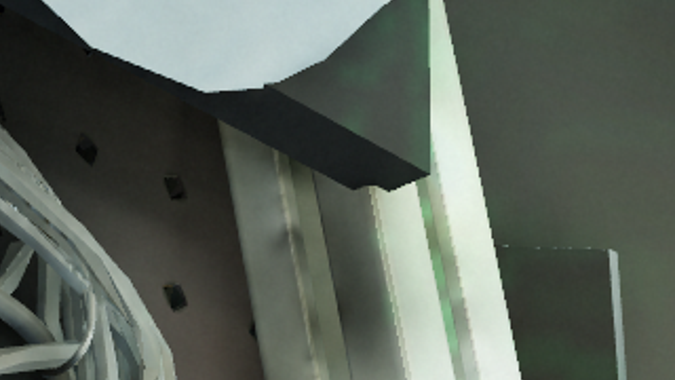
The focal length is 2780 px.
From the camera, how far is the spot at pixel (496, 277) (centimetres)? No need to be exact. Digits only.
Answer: 60
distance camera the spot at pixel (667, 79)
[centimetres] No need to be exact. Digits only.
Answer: 78
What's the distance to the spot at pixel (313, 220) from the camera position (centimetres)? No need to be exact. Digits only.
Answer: 60
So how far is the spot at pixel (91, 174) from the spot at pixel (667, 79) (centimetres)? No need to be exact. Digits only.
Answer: 26
